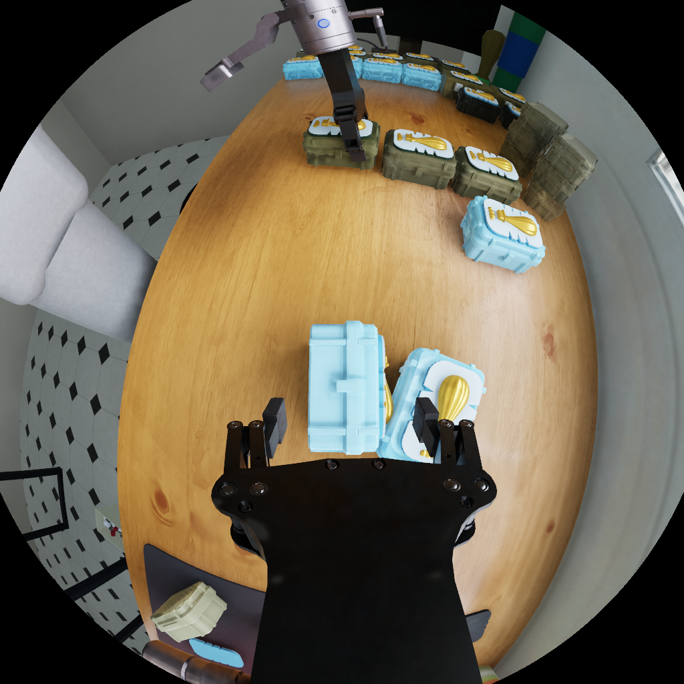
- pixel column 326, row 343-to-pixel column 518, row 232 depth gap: 3.9 centimeters
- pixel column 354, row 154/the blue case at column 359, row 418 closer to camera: The blue case at column 359, row 418
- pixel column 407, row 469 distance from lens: 7.6 centimeters
